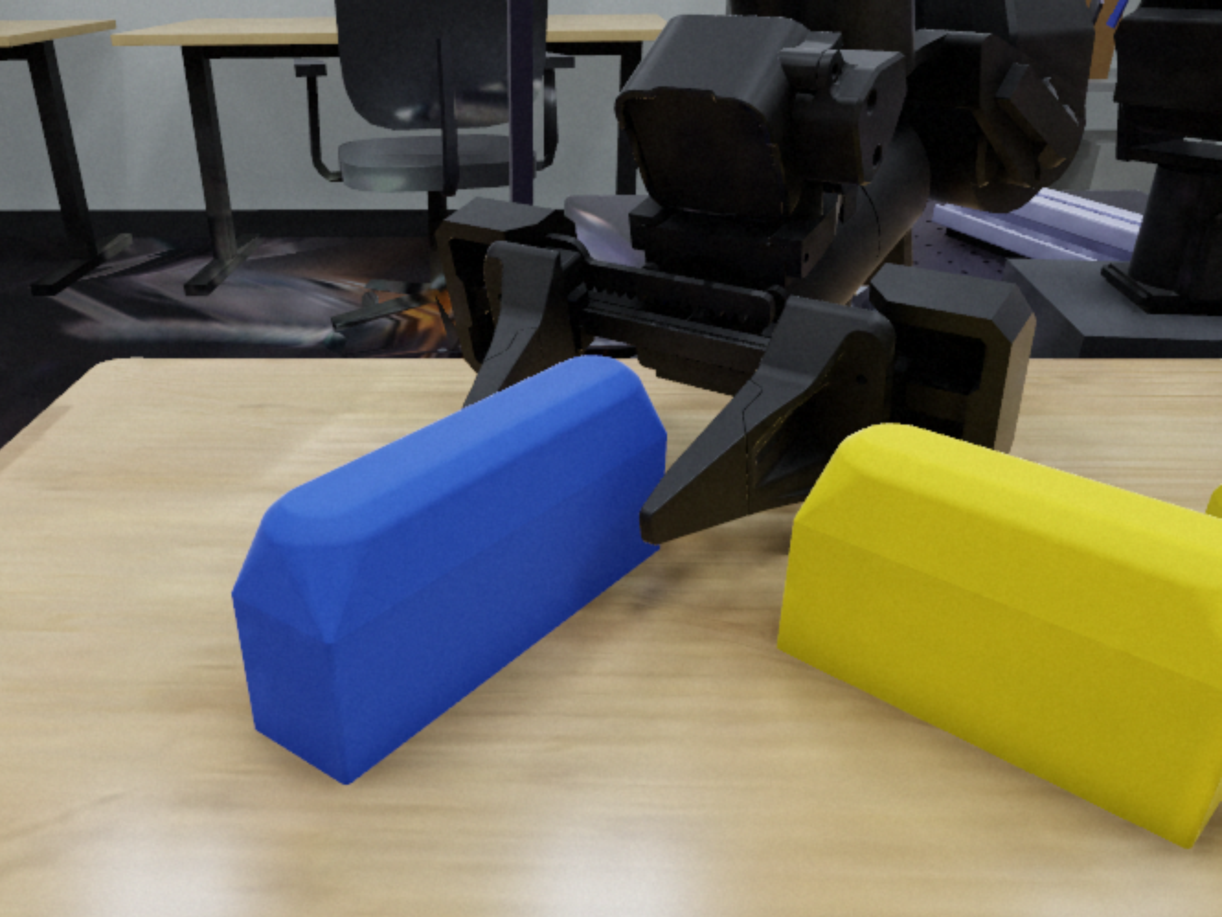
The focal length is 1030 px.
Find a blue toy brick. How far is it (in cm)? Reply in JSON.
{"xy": [467, 583], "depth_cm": 23.6}
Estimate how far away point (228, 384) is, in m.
0.432
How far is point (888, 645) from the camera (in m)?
0.239
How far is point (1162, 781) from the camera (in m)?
0.203
